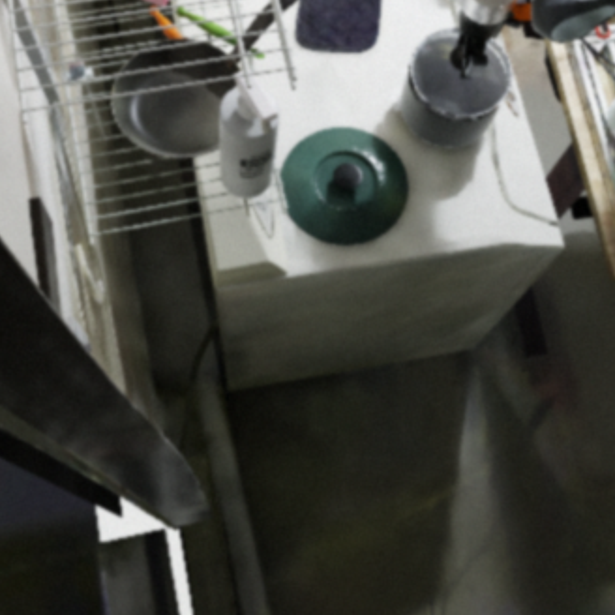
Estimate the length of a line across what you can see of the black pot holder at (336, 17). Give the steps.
Actual span ≈ 17.2 cm
Edges: (296, 15), (380, 15)
Span in the image = 380 - 296 = 84 px
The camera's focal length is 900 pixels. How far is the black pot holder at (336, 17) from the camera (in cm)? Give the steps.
Depth = focal length × actual span / span in the image = 900 × 17.2 / 84 = 184.3 cm
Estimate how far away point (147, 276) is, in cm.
255.2
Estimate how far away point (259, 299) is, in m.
1.71
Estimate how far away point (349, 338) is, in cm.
213.7
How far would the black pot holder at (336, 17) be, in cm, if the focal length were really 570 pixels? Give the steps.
Depth = focal length × actual span / span in the image = 570 × 17.2 / 84 = 116.7 cm
